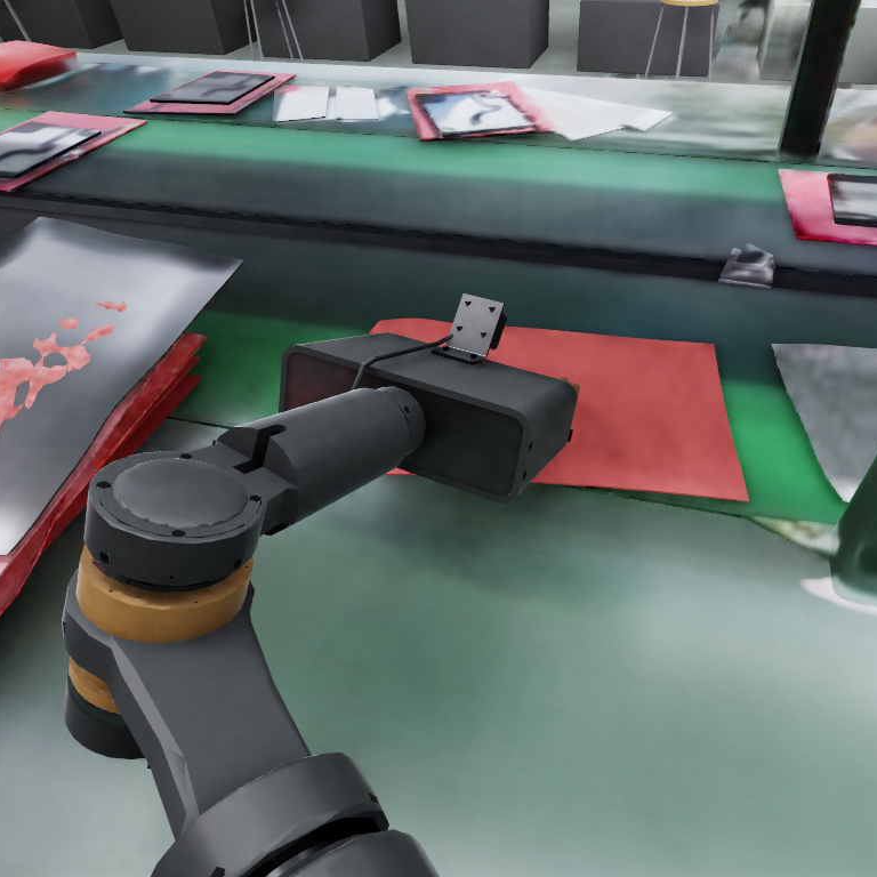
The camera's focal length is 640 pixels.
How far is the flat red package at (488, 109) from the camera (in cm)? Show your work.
Actual size ≈ 19.8 cm
Opposite edges: (412, 115), (535, 106)
Size in pixels = sqrt((535 - 412)^2 + (115 - 106)^2) = 123 px
Depth = focal length * actual size / size in pixels = 640 * 19.8 / 123 = 103.0 cm
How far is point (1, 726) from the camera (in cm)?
31.2
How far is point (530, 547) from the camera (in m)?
0.385
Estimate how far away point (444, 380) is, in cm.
32.2
